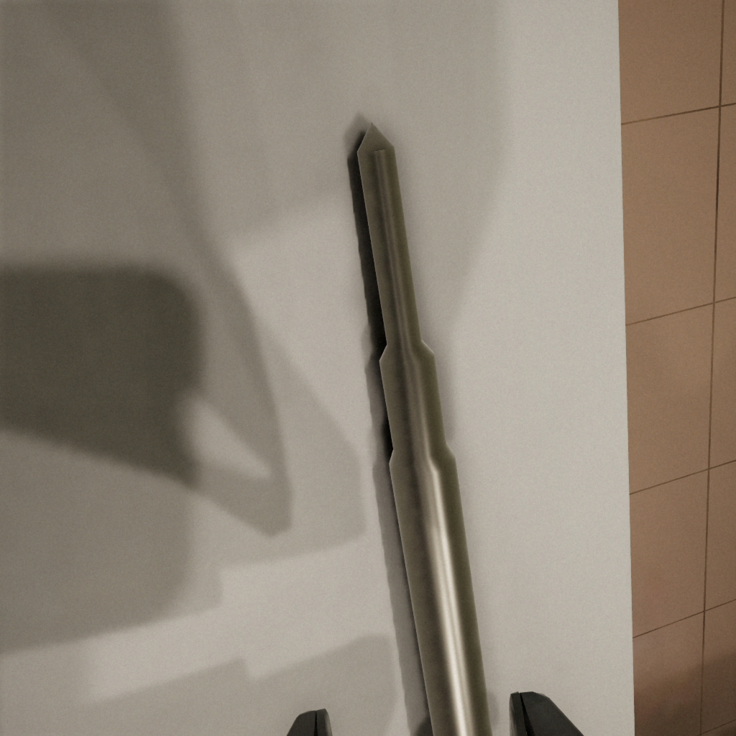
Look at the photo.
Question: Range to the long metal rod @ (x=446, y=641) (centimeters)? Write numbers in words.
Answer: twelve centimetres

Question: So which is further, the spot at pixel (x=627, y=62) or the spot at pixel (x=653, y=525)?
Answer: the spot at pixel (x=653, y=525)

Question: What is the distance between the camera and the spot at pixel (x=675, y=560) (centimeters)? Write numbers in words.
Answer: one hundred fifty-four centimetres

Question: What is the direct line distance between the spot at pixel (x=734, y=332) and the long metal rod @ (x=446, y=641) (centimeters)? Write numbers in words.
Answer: one hundred forty-four centimetres

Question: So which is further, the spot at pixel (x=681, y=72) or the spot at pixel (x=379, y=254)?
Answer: the spot at pixel (x=681, y=72)

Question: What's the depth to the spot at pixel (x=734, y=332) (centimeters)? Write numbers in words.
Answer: one hundred forty-two centimetres

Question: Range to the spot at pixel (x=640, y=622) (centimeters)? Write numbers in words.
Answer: one hundred fifty-six centimetres

